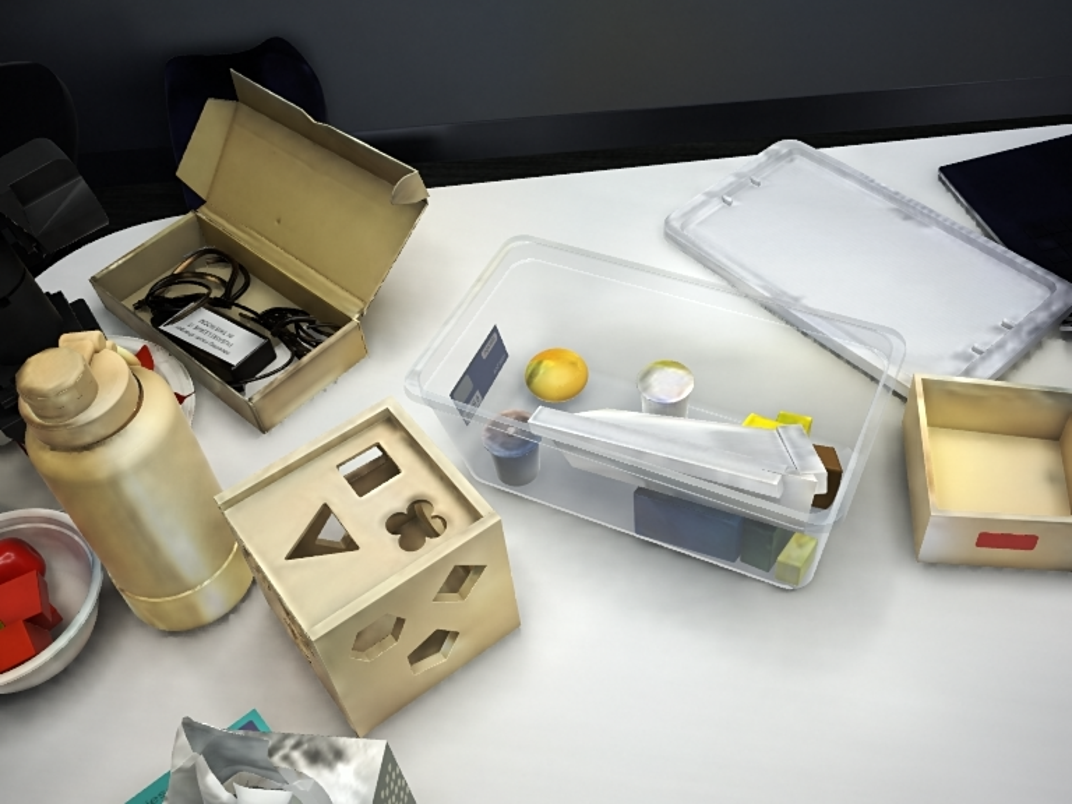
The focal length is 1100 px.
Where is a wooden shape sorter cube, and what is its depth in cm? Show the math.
Position in the image: (408, 639)
Opposite edges: (304, 444), (457, 669)
Apparent size = sqrt((457 - 304)^2 + (669 - 444)^2) = 272 px
Real size: about 19.2 cm
Depth = focal length * real size / apparent size = 1100 * 19.2 / 272 = 77.6 cm
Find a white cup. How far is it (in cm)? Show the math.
Position in the image: (662, 383)
Opposite edges: (636, 384), (690, 390)
Apparent size = sqrt((690 - 636)^2 + (390 - 384)^2) = 54 px
Real size: about 4.3 cm
Depth = focal length * real size / apparent size = 1100 * 4.3 / 54 = 87.6 cm
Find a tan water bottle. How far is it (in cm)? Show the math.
Position in the image: (152, 545)
Opposite edges: (88, 542), (211, 468)
Apparent size = sqrt((211 - 88)^2 + (542 - 468)^2) = 144 px
Real size: about 9.4 cm
Depth = focal length * real size / apparent size = 1100 * 9.4 / 144 = 71.8 cm
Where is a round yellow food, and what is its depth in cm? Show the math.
Position in the image: (543, 376)
Opposite edges: (524, 374), (588, 374)
Apparent size = 588 - 524 = 64 px
Real size: about 5.4 cm
Depth = focal length * real size / apparent size = 1100 * 5.4 / 64 = 92.8 cm
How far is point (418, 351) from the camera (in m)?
1.00
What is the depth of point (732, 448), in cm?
74.7
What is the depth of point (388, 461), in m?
0.81
